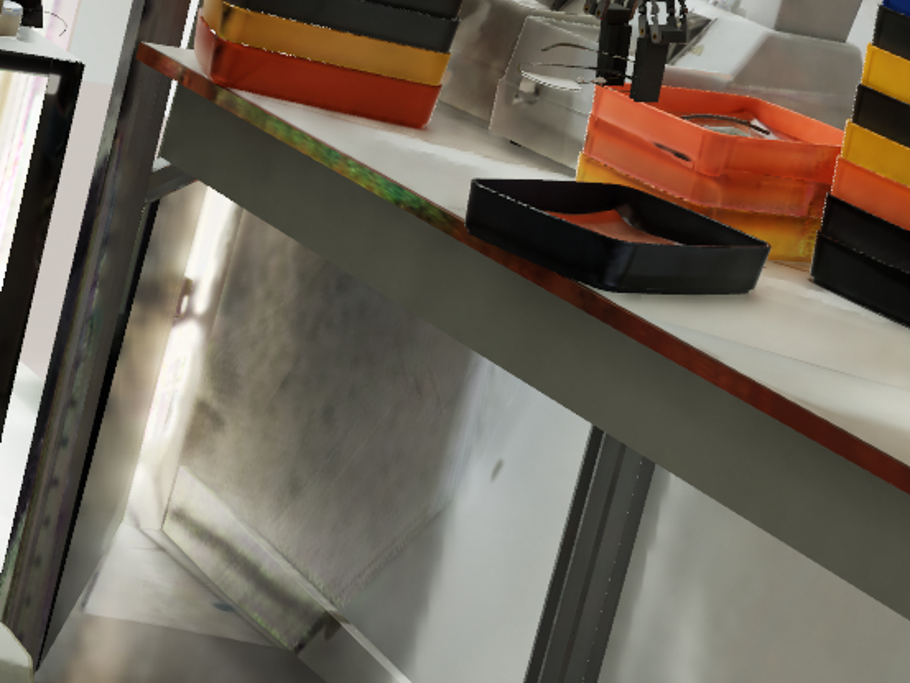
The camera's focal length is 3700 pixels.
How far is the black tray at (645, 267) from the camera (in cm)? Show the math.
True span ≈ 26.2 cm
Edge pixels: (469, 189), (756, 285)
Span in the image = √((756 − 469)² + (285 − 189)²) = 303 px
Depth = focal length × true span / span in the image = 3700 × 26.2 / 303 = 319.9 cm
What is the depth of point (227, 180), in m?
3.541
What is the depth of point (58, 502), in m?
3.693
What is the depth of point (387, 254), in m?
3.300
